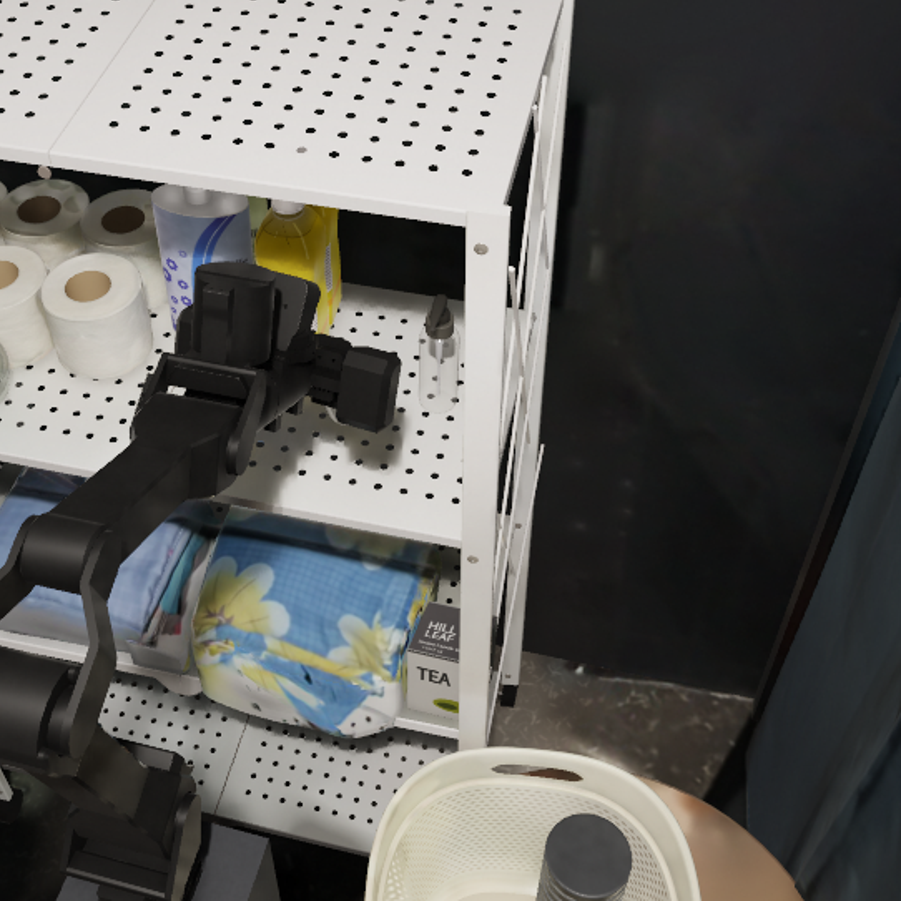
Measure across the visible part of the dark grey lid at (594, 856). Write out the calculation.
Real size: about 7.7 cm
Endpoints: (545, 856), (631, 856)
Size in the image = 631 - 545 = 86 px
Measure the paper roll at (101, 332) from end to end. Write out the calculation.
Real size: about 13.2 cm
Endpoints: (82, 254), (113, 377)
Size in the image = sqrt((113 - 82)^2 + (377 - 254)^2) = 127 px
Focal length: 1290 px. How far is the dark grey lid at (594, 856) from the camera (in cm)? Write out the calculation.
Depth = focal length * real size / size in the image = 1290 * 7.7 / 86 = 115.5 cm
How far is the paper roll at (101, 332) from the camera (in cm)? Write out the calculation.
Depth = focal length * real size / size in the image = 1290 * 13.2 / 127 = 134.1 cm
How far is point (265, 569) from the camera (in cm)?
144.9
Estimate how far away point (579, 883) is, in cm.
113.5
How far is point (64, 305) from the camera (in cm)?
130.0
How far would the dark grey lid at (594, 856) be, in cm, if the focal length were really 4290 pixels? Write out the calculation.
Depth = focal length * real size / size in the image = 4290 * 7.7 / 86 = 384.1 cm
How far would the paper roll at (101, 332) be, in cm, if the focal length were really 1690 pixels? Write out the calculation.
Depth = focal length * real size / size in the image = 1690 * 13.2 / 127 = 175.7 cm
